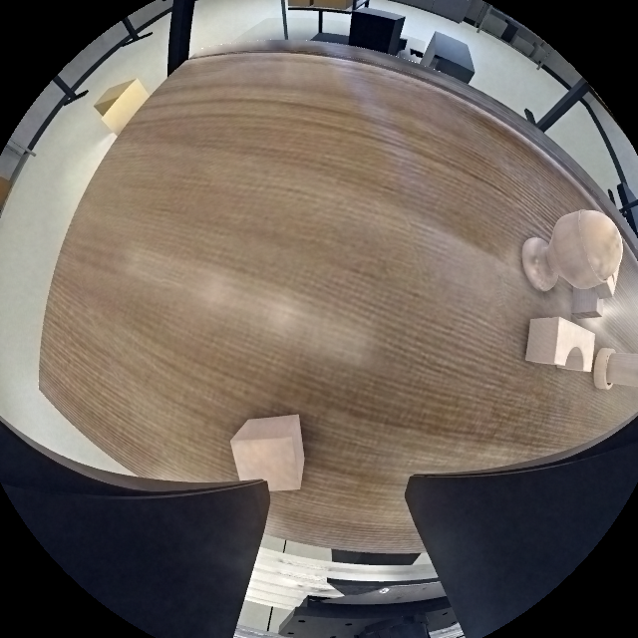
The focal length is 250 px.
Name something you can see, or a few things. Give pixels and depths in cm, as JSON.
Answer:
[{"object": "wooden egg cup", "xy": [565, 237], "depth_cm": 8.7}, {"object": "light wooden arch block", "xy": [574, 344], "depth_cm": 10.1}, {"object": "wooden cube", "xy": [274, 450], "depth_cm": 9.6}]

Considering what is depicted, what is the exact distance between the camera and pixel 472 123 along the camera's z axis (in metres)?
0.142

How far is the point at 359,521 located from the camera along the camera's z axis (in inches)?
4.86

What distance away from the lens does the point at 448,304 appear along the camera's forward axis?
13.2cm

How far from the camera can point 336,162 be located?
0.449ft

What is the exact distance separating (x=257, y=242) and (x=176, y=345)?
0.077 m

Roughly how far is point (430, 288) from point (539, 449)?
17.5 centimetres

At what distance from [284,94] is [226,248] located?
0.477ft

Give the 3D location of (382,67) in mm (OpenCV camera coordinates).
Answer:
(62, -245, 145)

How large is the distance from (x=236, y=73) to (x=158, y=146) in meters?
0.109

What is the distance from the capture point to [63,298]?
0.130 m

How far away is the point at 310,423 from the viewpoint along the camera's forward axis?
12.8 centimetres

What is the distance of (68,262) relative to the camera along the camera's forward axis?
0.132 meters

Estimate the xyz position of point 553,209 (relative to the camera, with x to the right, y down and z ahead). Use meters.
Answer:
(0.219, -0.102, 0.139)

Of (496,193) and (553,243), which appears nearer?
(553,243)

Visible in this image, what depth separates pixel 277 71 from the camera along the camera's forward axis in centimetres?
14.4

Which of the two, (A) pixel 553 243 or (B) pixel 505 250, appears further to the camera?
(B) pixel 505 250

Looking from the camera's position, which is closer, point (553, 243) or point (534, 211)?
point (553, 243)
